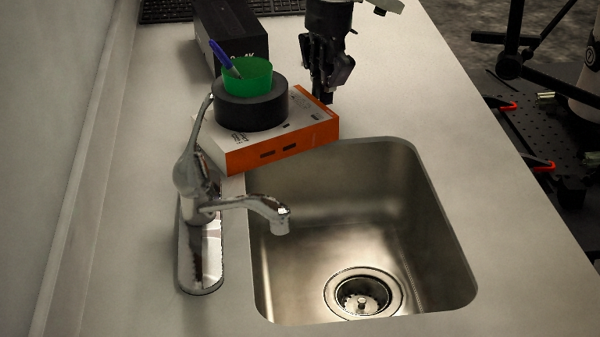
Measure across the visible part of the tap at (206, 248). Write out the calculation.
Physical size ~ 5.7 cm
Endpoints: (178, 248), (223, 248)
Apparent size = 223 - 178 = 45 px
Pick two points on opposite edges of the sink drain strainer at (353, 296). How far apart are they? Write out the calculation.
Physical size ~ 7.9 cm
Endpoints: (335, 296), (388, 296)
Apparent size = 388 - 335 = 53 px
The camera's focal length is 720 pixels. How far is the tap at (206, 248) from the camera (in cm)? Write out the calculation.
Distance = focal length * physical size / apparent size = 720 * 5.7 / 45 = 91.2 cm
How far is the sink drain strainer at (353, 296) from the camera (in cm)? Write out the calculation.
Distance = focal length * physical size / apparent size = 720 * 7.9 / 53 = 107.3 cm
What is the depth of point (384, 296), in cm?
108.3
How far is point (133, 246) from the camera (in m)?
0.933
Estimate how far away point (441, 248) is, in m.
1.022
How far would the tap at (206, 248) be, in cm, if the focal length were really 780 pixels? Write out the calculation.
Distance = focal length * physical size / apparent size = 780 * 5.7 / 45 = 98.8 cm
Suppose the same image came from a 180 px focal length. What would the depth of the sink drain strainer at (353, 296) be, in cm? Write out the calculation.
Distance = focal length * physical size / apparent size = 180 * 7.9 / 53 = 26.8 cm
